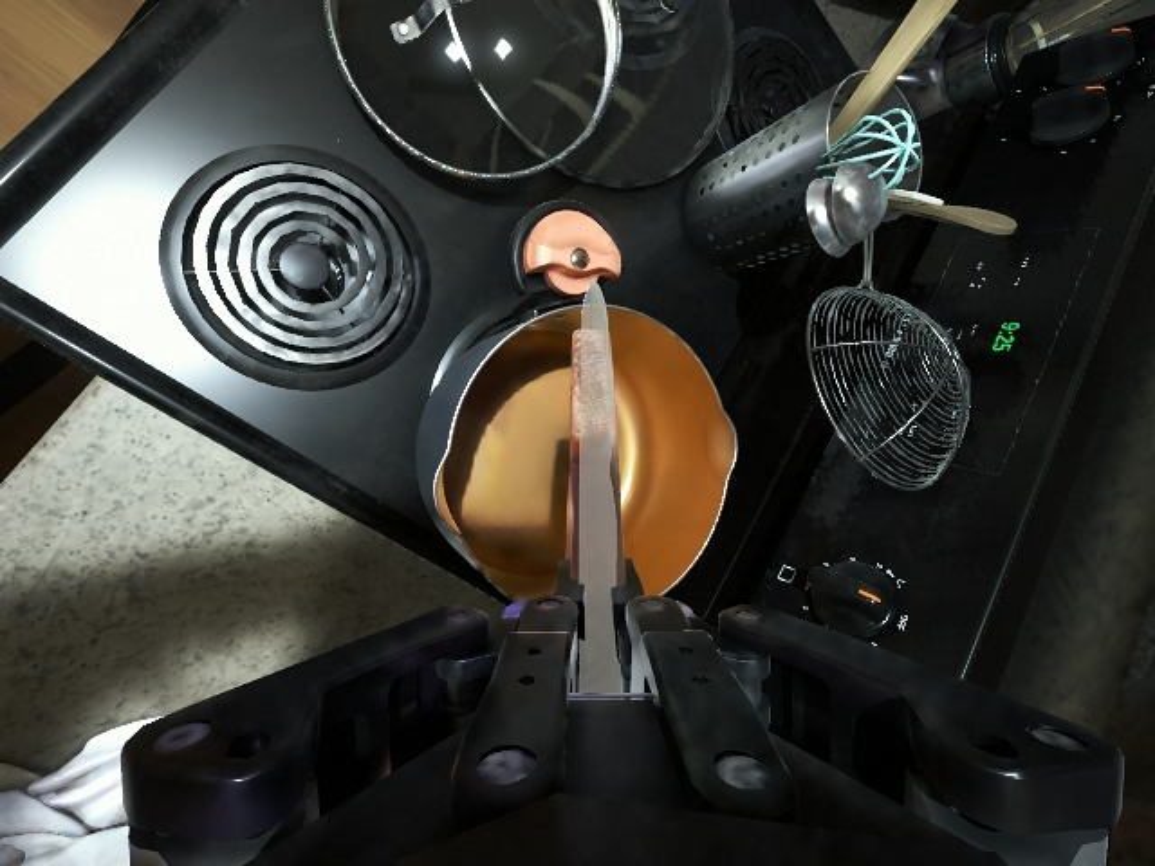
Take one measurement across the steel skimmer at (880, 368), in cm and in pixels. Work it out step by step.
True size ≈ 13.9 cm
Opposite edges: (823, 293), (951, 459)
Apparent size = sqrt((951 - 823)^2 + (459 - 293)^2) = 210 px
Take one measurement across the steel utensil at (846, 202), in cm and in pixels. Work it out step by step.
True size ≈ 4.8 cm
Opposite edges: (833, 180), (866, 236)
Apparent size = sqrt((866 - 833)^2 + (236 - 180)^2) = 65 px
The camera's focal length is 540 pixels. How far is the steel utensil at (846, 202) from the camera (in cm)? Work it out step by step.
Depth = focal length * true size / apparent size = 540 * 4.8 / 65 = 39.9 cm
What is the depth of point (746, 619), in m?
0.106
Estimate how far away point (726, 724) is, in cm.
6.7
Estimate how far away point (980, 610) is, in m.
0.333
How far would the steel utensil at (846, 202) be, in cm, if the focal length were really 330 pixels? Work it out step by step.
Depth = focal length * true size / apparent size = 330 * 4.8 / 65 = 24.4 cm
